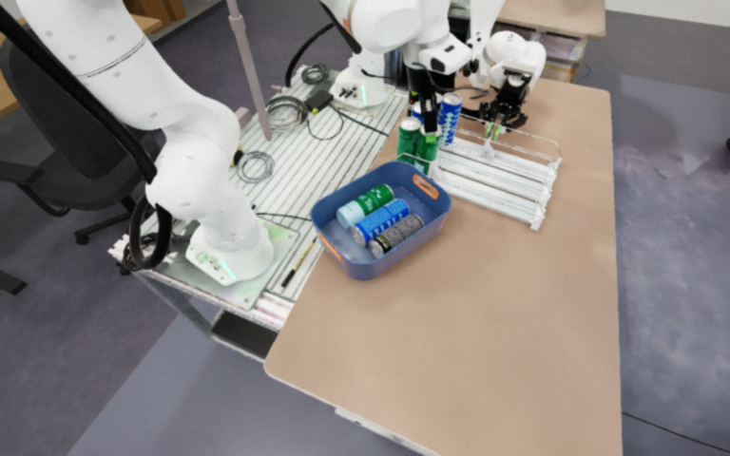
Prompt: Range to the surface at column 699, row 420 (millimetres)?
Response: 1359

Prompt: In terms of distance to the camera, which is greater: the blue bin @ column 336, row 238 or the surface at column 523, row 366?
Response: blue bin @ column 336, row 238

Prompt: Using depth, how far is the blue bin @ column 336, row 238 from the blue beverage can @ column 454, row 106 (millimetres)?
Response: 451

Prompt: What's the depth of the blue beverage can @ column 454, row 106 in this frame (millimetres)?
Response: 875

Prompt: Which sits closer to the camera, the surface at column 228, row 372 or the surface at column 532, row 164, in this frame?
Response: surface at column 532, row 164

